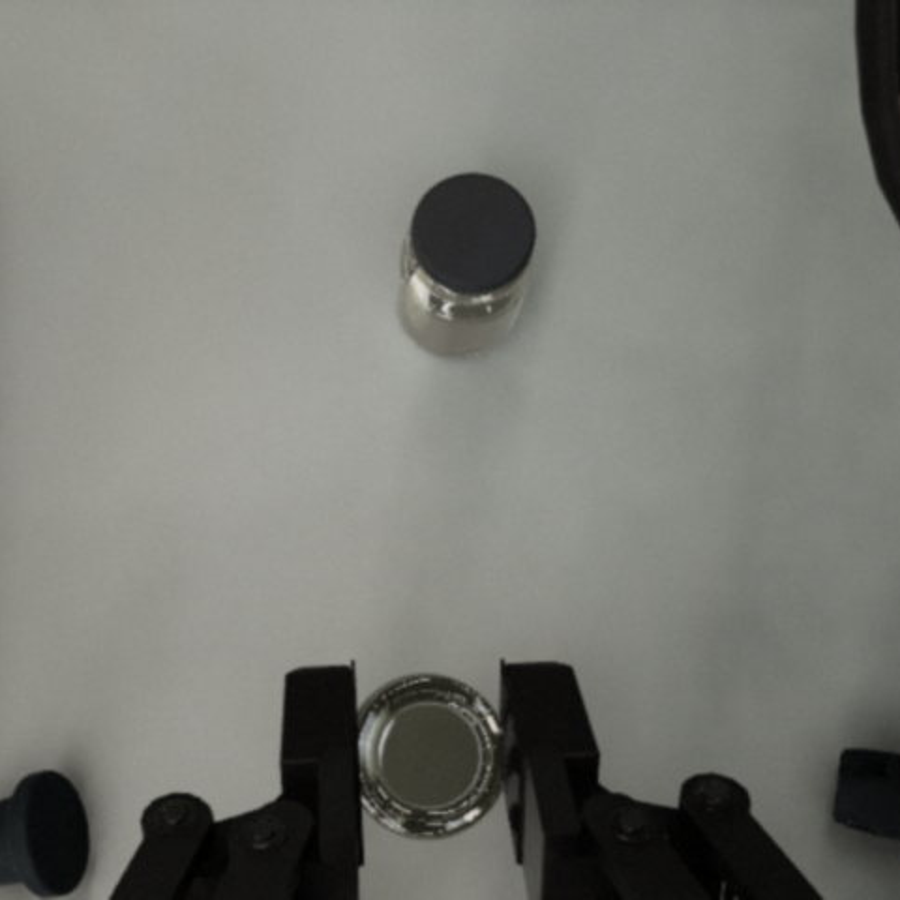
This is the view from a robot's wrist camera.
(1) Along the approach direction, how far must the gripper still advance to reach the dark rubber stopper at 30,848 in m?
Solution: 0.01 m
(2) Vertically, in the tool's frame, how far is it from the tool tip's line to the dark rubber stopper at 30,848 in m?
Solution: down by 0.04 m
(3) I need to center on the dark rubber stopper at 30,848. Shift left or right?
Solution: left
